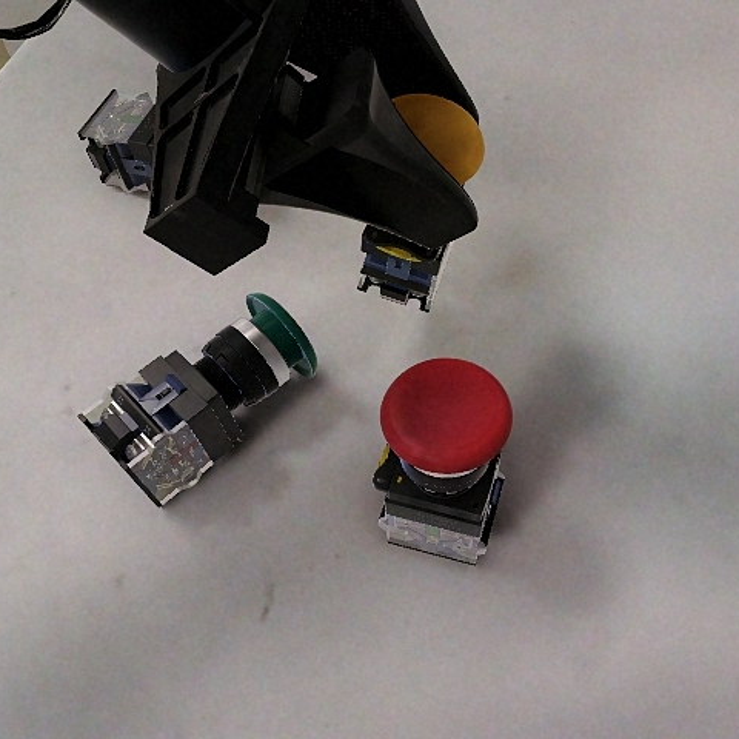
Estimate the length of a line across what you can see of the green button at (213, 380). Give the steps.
Actual span ≈ 7.6 cm
Edge pixels: (118, 464), (290, 314)
Span in the image = √((290 - 118)² + (464 - 314)²) = 228 px
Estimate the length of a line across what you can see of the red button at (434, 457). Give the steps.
Actual span ≈ 3.8 cm
Edge pixels: (383, 450), (498, 467)
Span in the image = √((498 - 383)² + (467 - 450)²) = 116 px
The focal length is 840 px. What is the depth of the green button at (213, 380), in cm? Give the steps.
Distance from the camera = focal length × actual span / span in the image = 840 × 7.6 / 228 = 28.0 cm
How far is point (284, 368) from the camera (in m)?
0.304
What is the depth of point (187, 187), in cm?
18.4
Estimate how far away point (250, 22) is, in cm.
19.8
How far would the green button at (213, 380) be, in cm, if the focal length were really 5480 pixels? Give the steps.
Distance from the camera = focal length × actual span / span in the image = 5480 × 7.6 / 228 = 182.7 cm
